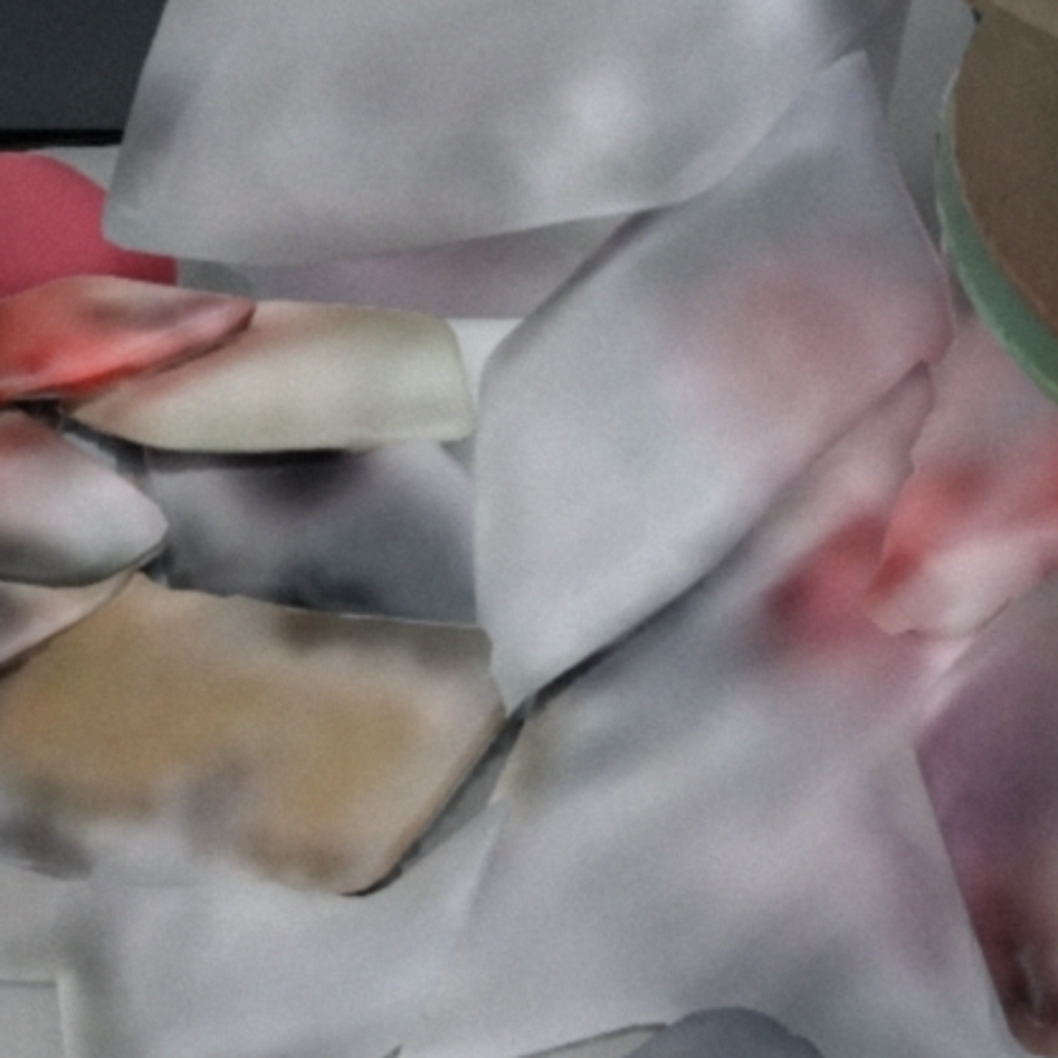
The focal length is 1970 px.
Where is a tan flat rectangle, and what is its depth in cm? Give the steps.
Location: (307, 745)
Edge pixels: (172, 885), (201, 592)
Span in pixels = sqrt((201 - 172)^2 + (885 - 592)^2) = 294 px
Actual span ≈ 4.7 cm
Distance = focal length * actual span / span in pixels = 1970 * 4.7 / 294 = 31.5 cm
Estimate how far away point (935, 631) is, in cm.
28.5
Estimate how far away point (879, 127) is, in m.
0.348
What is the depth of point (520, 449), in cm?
31.6
